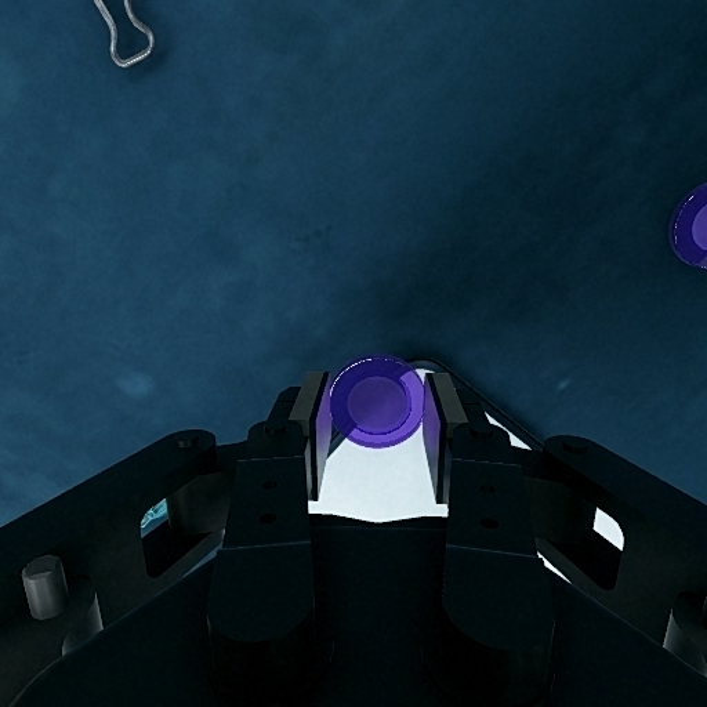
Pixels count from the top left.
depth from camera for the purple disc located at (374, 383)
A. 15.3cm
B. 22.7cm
A
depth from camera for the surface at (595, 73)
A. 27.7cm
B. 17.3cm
B
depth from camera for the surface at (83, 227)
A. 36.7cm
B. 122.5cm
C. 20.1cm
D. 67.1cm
C
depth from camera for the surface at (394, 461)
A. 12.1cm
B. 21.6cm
B
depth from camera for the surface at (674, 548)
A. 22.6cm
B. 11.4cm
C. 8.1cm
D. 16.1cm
C
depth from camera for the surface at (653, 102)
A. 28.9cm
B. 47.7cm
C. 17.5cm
C
